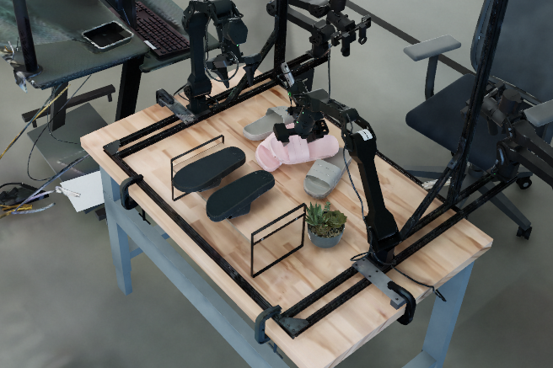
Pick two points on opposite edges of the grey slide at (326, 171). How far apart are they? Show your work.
Real size ≈ 10.3 cm
Edge pixels: (313, 163), (339, 180)
Size in pixels = √((339 - 313)² + (180 - 163)²) = 31 px
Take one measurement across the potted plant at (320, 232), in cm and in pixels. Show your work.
Real size ≈ 11.5 cm
Edge pixels: (316, 245), (328, 210)
Size in pixels = √((328 - 316)² + (245 - 210)²) = 37 px
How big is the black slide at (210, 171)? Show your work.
Real size ≈ 23.7 cm
Edge pixels: (175, 187), (246, 156)
Size in pixels = √((246 - 175)² + (187 - 156)²) = 77 px
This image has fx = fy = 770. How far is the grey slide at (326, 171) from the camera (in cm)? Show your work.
Distance from the camera = focal length · real size / size in pixels = 770 · 10.3 / 31 = 255.8 cm
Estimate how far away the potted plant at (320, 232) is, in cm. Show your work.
Distance from the camera = focal length · real size / size in pixels = 770 · 11.5 / 37 = 239.3 cm
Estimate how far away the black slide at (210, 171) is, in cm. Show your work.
Distance from the camera = focal length · real size / size in pixels = 770 · 23.7 / 77 = 237.0 cm
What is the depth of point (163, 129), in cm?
276.2
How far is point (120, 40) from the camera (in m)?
2.940
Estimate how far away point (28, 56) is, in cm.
270.7
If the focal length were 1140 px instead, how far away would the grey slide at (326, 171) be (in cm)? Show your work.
Distance from the camera = focal length · real size / size in pixels = 1140 · 10.3 / 31 = 378.8 cm
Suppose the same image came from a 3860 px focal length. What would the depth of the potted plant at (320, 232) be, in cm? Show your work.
Distance from the camera = focal length · real size / size in pixels = 3860 · 11.5 / 37 = 1199.7 cm
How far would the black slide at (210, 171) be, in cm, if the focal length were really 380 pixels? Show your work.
Distance from the camera = focal length · real size / size in pixels = 380 · 23.7 / 77 = 117.0 cm
